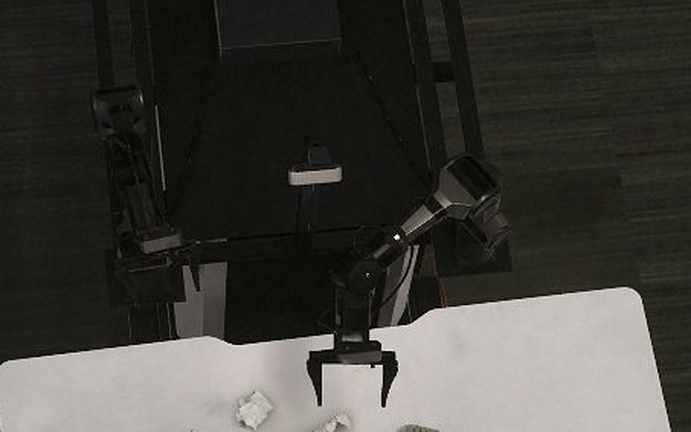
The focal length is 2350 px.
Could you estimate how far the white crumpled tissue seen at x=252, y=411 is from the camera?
4.21 meters

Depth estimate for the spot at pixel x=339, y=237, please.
4.40 meters

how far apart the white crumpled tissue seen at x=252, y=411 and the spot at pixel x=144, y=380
0.21 meters

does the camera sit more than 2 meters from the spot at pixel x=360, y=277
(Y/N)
Y

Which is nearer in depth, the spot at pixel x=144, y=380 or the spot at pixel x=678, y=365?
the spot at pixel x=144, y=380

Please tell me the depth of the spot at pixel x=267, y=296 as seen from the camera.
4.65 meters

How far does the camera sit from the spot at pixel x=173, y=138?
4.46 meters

